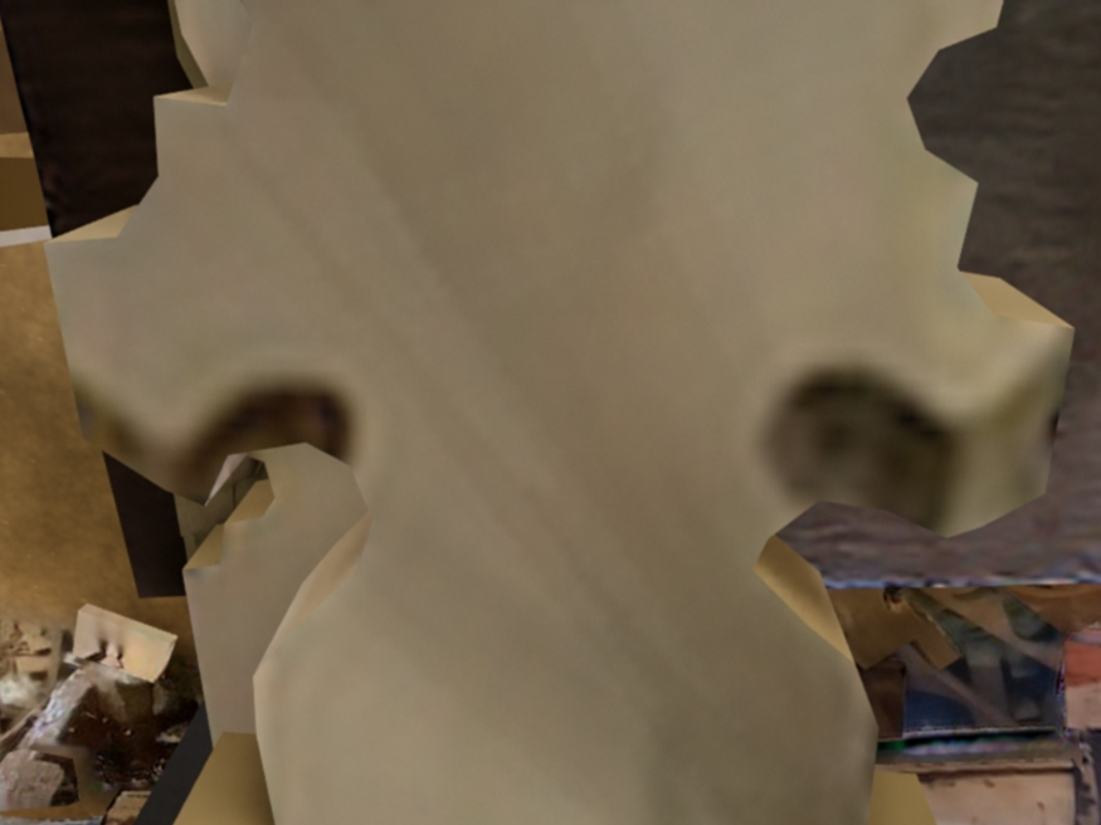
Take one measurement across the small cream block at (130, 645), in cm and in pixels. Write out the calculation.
Actual size: about 8.2 cm
Endpoints: (75, 627), (168, 659)
Size in the image = sqrt((168 - 75)^2 + (659 - 627)^2) = 98 px
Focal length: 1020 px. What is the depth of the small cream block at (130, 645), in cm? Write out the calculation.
Distance from the camera = focal length * actual size / size in the image = 1020 * 8.2 / 98 = 85.3 cm
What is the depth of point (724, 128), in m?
0.060
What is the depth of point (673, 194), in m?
0.062
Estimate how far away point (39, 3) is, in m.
0.123
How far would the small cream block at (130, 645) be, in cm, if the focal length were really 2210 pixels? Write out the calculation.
Distance from the camera = focal length * actual size / size in the image = 2210 * 8.2 / 98 = 184.9 cm
